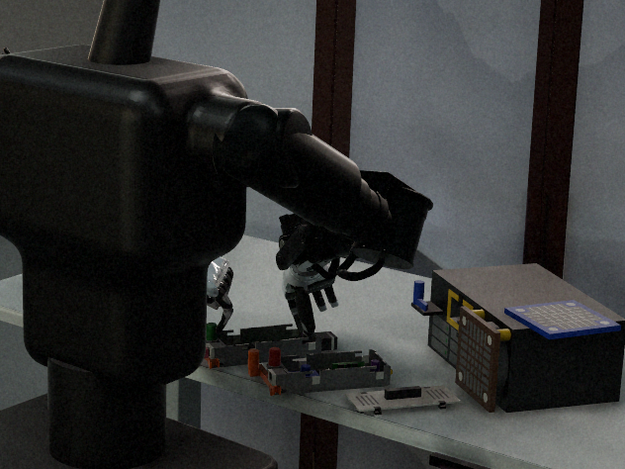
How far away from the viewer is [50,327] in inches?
74.86

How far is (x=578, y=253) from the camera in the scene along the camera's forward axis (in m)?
2.589

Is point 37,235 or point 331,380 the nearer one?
point 37,235

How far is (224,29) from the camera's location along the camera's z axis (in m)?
3.041

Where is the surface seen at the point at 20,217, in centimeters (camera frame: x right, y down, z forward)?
(-35.3, -2.1, 185.8)

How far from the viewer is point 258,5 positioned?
2.971 meters

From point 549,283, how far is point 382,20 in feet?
2.327

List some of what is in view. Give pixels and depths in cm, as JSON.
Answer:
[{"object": "brown square plate", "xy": [476, 358], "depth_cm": 213.7}, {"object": "blue square plate", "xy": [541, 322], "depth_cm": 209.7}, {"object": "cover", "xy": [392, 396], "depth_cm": 213.2}]

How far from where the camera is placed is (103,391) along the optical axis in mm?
1878

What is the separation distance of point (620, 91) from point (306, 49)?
2.228 feet

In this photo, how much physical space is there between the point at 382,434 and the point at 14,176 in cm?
61.9

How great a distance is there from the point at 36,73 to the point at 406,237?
19.34 inches

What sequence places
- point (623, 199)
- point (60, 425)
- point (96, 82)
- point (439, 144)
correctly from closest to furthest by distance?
point (96, 82), point (60, 425), point (623, 199), point (439, 144)

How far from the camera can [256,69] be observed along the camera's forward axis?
3.006 m

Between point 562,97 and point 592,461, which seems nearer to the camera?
point 592,461

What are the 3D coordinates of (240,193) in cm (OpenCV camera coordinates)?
(-8.6, -4.9, 184.6)

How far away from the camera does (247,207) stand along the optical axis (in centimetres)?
309.1

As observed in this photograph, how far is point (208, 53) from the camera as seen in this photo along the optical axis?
3083 millimetres
